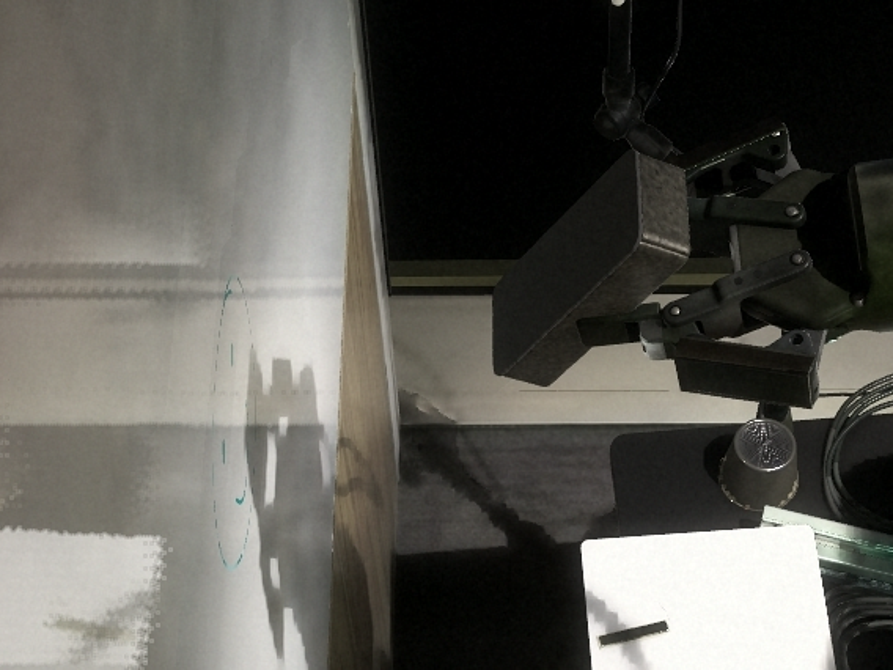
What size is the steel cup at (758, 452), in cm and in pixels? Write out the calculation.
True span: about 8.8 cm
Edge pixels: (758, 418), (758, 512)
Span in pixels = 512 - 418 = 94 px
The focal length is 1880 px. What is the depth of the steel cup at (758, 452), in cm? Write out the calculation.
Distance = focal length * true span / span in pixels = 1880 * 8.8 / 94 = 176.0 cm
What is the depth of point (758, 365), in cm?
79.8
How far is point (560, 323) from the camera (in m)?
0.840
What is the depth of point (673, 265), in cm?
80.0
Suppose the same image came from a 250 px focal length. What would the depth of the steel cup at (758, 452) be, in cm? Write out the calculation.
Distance = focal length * true span / span in pixels = 250 * 8.8 / 94 = 23.4 cm
